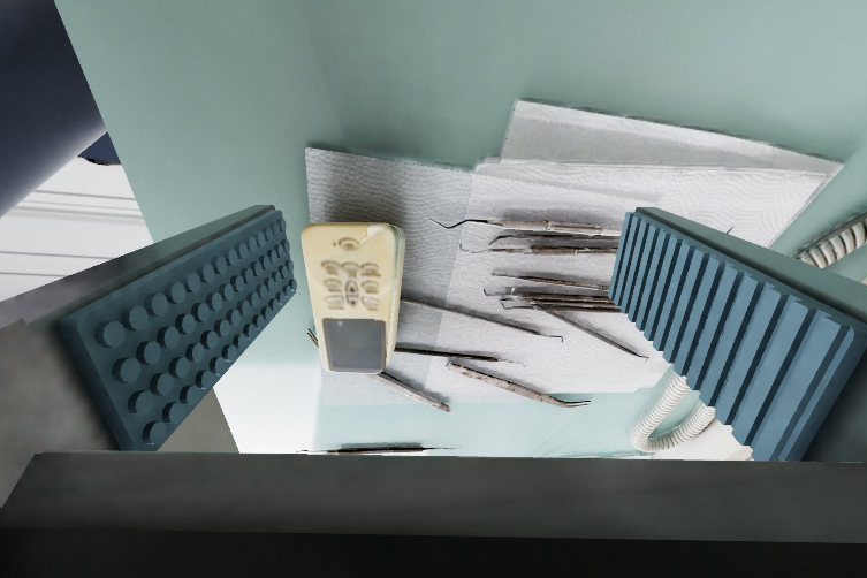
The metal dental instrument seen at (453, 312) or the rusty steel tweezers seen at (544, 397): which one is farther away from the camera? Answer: The rusty steel tweezers.
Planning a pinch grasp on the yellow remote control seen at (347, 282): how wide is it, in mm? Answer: 51 mm.
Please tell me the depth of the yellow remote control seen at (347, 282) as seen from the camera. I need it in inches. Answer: 8.5 in.
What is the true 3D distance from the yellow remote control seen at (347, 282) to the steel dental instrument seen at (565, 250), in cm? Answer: 13.3 cm.
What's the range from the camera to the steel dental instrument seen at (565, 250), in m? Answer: 0.241 m.
